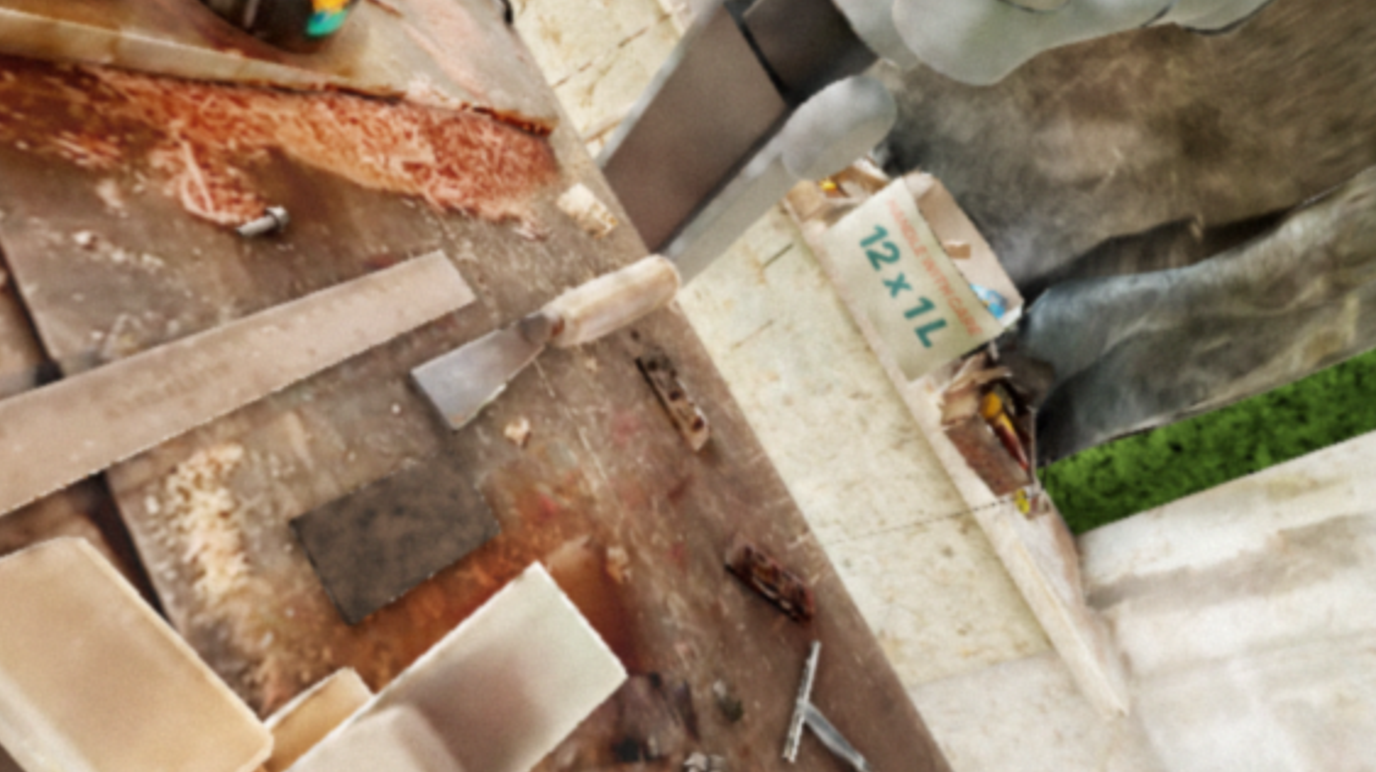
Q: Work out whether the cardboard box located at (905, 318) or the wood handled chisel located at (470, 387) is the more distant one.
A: The cardboard box.
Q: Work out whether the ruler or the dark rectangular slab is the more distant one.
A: The dark rectangular slab.
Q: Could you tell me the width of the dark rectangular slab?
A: 2.1in.
